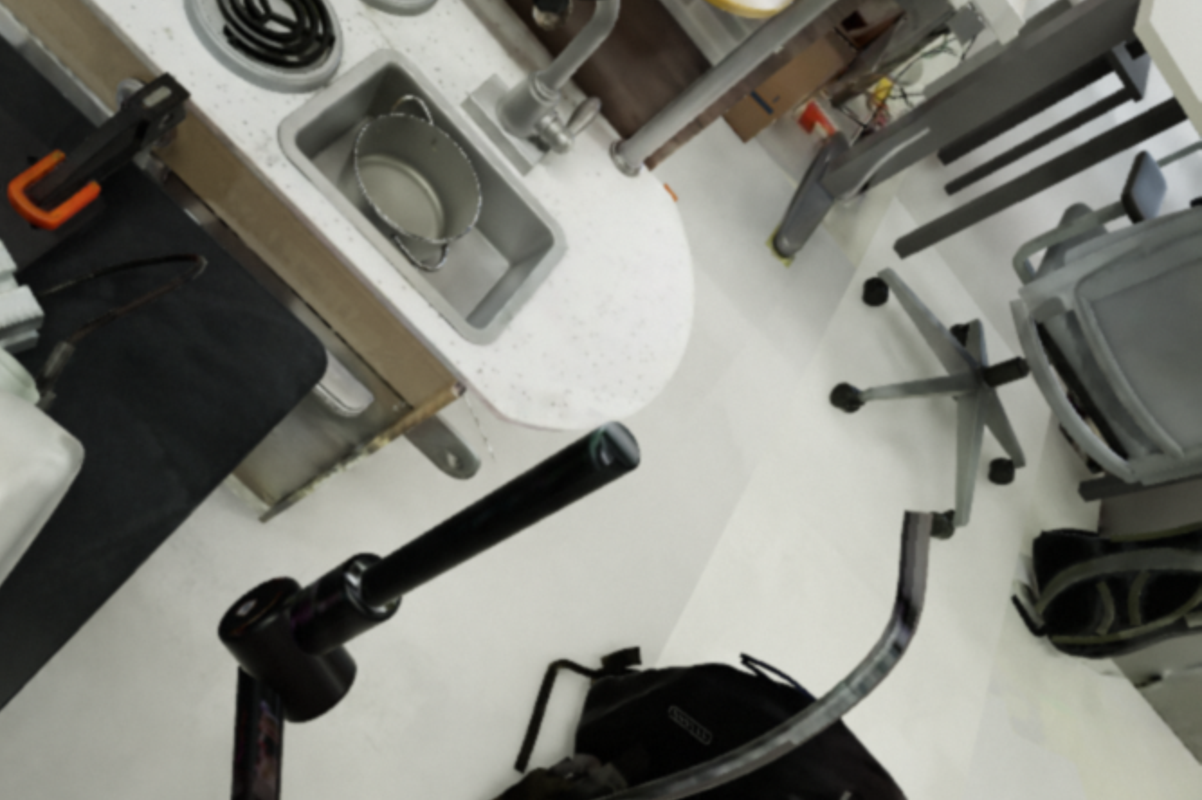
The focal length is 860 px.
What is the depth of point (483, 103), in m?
0.819
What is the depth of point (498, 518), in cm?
23.8
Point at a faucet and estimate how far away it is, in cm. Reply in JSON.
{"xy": [552, 78], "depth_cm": 77.6}
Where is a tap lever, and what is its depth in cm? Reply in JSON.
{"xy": [552, 136], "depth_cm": 81.6}
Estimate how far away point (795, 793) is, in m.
1.078
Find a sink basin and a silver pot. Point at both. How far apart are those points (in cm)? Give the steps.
Sink basin: at (318, 145), depth ≈ 78.3 cm
Silver pot: at (431, 188), depth ≈ 85.7 cm
Gap in the image plane ≈ 9.8 cm
Depth gap = 85.7 − 78.3 = 7.4 cm
Straight-line distance = √(gap in the image plane² + depth gap²) = √(9.8² + 7.4²) = 12.3 cm
